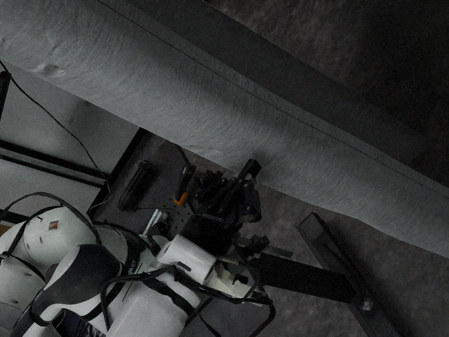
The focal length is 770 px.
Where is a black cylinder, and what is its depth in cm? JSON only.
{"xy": [125, 195], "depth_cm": 204.0}
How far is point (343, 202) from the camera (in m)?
1.40
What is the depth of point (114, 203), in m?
2.12
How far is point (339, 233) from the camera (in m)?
2.64
